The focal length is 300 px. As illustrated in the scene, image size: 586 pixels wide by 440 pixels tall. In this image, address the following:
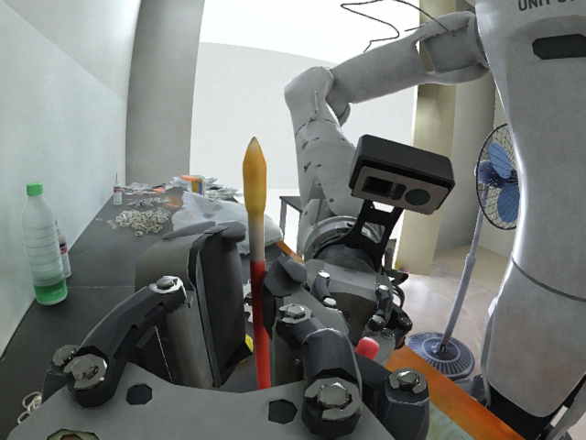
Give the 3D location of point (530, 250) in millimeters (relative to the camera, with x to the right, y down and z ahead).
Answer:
(294, 38, 289)

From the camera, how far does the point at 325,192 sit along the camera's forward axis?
13.47 inches

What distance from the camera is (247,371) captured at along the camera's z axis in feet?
1.137

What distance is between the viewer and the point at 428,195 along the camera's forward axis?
18.3 cm

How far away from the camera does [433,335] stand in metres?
1.521

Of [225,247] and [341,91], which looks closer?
[225,247]

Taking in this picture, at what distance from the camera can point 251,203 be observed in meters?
0.112

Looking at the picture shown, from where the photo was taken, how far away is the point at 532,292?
0.909 ft

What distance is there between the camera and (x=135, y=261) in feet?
2.046

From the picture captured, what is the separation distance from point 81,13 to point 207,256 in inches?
35.66

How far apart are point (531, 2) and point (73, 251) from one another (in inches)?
38.00

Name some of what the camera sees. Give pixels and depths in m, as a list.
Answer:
- red glue brush (251, 159): 0.109 m
- translucent green-capped bottle (49, 292): 0.382 m

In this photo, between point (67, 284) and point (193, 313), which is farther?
point (67, 284)

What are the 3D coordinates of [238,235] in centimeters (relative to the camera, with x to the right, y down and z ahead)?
(-1.7, 0.5, 9.2)

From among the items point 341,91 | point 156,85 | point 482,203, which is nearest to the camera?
point 341,91

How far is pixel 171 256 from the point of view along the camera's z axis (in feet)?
0.262

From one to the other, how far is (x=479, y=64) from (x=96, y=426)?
56.4 cm

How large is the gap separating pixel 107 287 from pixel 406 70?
67.5 cm
